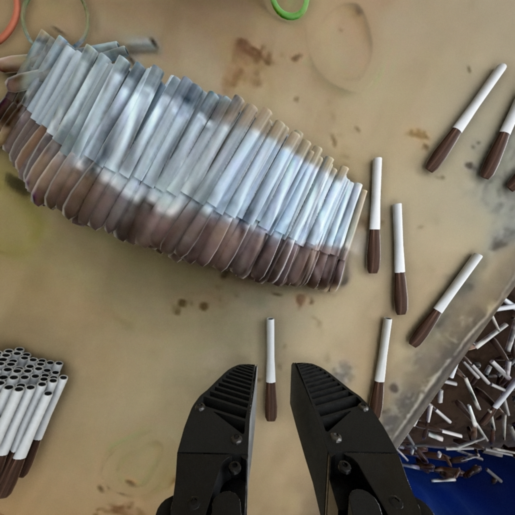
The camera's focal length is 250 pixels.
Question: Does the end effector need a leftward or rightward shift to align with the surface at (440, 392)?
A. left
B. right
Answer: B. right

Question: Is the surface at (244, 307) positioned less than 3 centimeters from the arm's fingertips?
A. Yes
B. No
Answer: B. No

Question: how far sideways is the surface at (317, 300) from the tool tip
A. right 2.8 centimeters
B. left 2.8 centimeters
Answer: A. right 2.8 centimeters

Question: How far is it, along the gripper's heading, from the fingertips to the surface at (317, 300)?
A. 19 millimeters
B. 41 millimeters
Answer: A. 19 millimeters

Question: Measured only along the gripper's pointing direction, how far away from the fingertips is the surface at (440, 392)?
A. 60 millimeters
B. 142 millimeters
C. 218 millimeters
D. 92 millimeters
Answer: B. 142 millimeters

